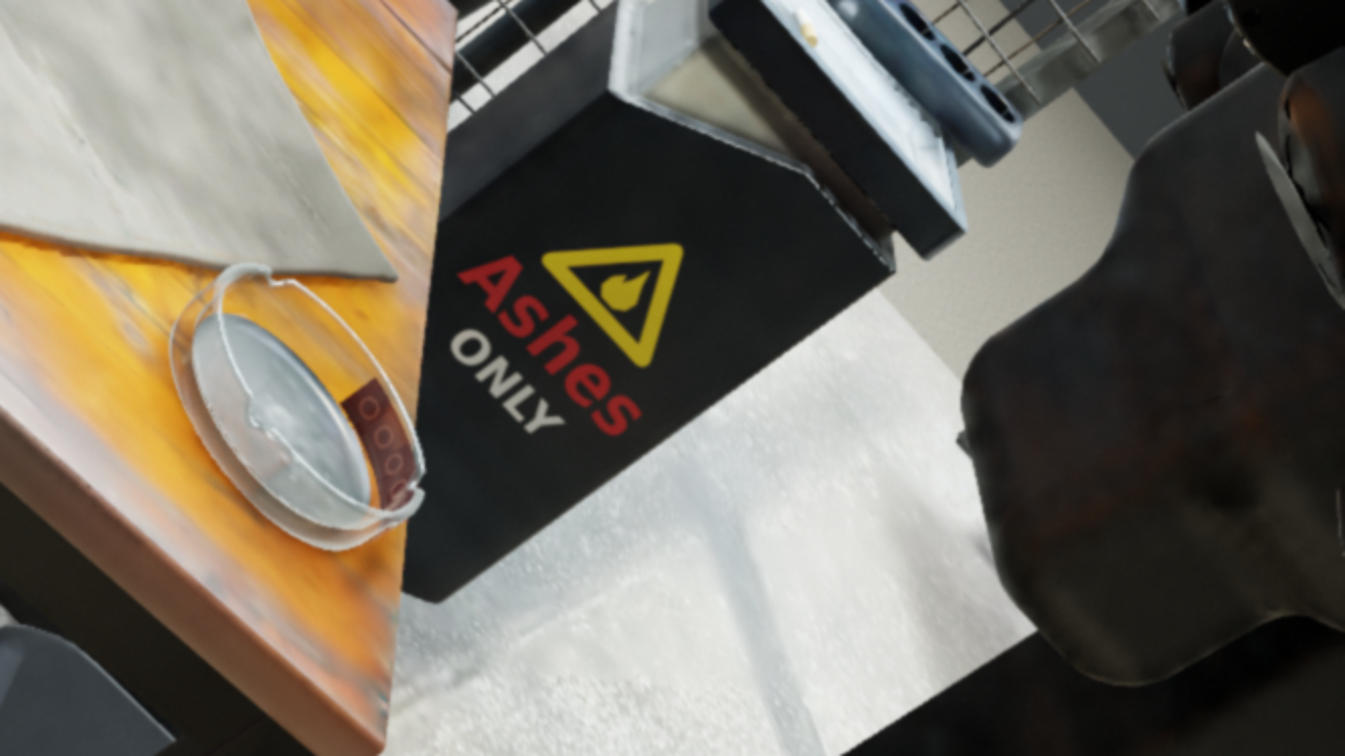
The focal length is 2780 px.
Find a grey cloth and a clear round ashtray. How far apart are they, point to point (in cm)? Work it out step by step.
Grey cloth: pixel (13, 39), depth ≈ 101.0 cm
Clear round ashtray: pixel (263, 429), depth ≈ 93.9 cm
Offset in the image plane ≈ 17.2 cm
Depth offset = 101.0 − 93.9 = 7.1 cm
Distance = √(offset in the image plane² + depth offset²) = √(17.2² + 7.1²) = 18.6 cm
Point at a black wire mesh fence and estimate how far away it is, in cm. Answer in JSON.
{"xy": [1129, 25], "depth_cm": 218.1}
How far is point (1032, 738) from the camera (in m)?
1.310
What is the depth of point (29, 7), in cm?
103.7
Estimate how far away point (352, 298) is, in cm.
113.2
